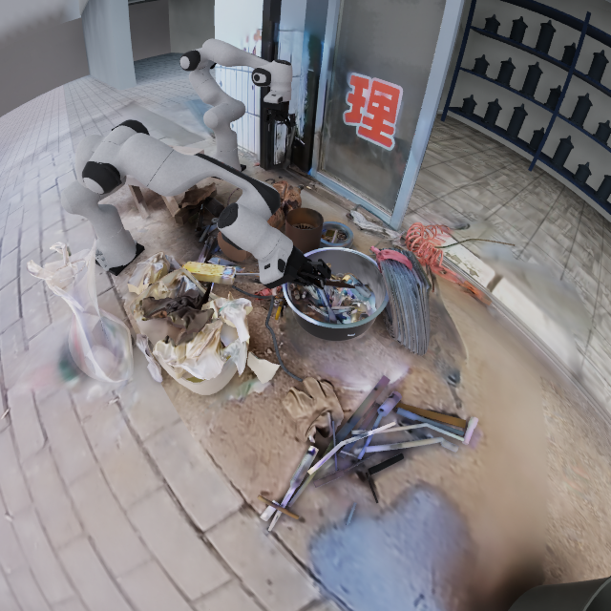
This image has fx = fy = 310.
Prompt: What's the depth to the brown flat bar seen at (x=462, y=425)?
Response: 78.3 cm

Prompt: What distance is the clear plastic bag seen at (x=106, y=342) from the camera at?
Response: 72.6 cm

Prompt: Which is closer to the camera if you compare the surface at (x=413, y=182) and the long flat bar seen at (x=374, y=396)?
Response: The long flat bar seen at (x=374, y=396)

